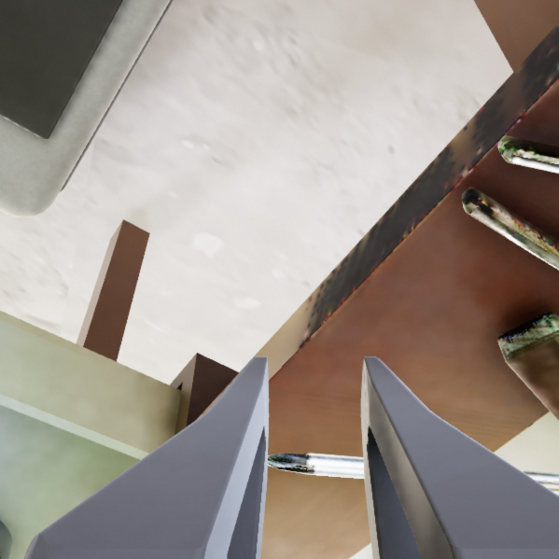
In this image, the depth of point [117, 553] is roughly 0.076 m.
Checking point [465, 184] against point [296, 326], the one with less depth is point [465, 184].
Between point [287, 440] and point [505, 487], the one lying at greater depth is point [287, 440].
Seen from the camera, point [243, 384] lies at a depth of 0.130 m.
